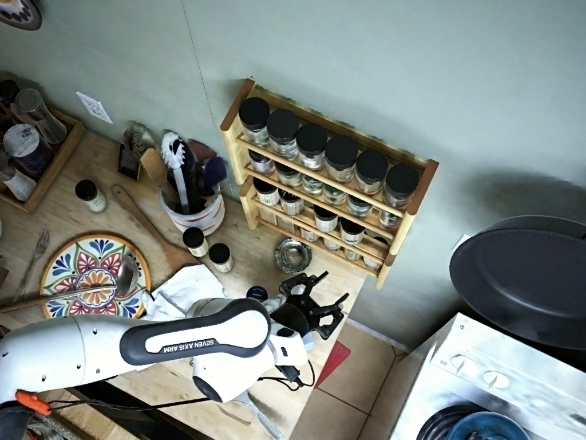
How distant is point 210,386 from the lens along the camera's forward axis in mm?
1212

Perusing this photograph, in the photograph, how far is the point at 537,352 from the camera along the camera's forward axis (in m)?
1.430

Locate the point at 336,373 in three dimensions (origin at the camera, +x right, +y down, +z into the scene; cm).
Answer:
(16.0, 56.1, 257.3)

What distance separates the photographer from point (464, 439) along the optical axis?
1.518 m

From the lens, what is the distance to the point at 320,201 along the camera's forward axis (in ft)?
4.031

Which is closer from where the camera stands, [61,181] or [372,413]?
[61,181]

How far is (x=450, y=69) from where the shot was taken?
812mm

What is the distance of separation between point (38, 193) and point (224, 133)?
0.883 m

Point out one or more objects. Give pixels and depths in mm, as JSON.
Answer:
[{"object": "wooden spice rack", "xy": [240, 147], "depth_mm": 1177}, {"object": "white pasta server", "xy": [178, 176], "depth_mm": 1597}, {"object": "metal ladle", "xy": [125, 288], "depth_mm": 1717}]

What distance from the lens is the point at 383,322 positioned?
7.730 feet

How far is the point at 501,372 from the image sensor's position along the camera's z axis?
1453mm

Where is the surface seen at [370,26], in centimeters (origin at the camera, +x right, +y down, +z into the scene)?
(8.9, -22.2, 80.9)

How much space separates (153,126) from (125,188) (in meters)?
0.289

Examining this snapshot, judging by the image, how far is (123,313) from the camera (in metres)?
1.701

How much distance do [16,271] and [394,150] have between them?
1104mm

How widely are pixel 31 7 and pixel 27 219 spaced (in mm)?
743

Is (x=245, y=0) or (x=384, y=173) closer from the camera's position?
(x=245, y=0)

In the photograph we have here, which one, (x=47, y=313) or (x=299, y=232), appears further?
(x=47, y=313)
